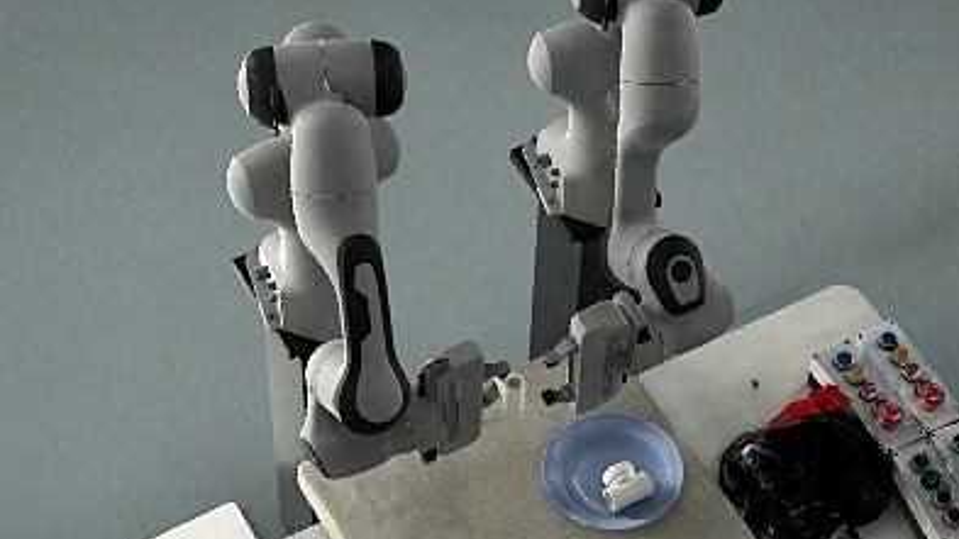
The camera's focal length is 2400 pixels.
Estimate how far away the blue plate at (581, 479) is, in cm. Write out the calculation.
True size ≈ 19.8 cm
Edges: (544, 470), (682, 470)
Size in the image = 682 - 544 = 138 px
Distance = focal length * true size / size in the image = 2400 * 19.8 / 138 = 344.3 cm
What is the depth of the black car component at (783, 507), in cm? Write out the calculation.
True size ≈ 9.7 cm
Edges: (759, 528), (809, 485)
Size in the image = sqrt((809 - 759)^2 + (528 - 485)^2) = 66 px
Distance = focal length * true size / size in the image = 2400 * 9.7 / 66 = 352.7 cm
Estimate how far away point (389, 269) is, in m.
4.639
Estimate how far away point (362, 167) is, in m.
3.076
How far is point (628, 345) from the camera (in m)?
3.290
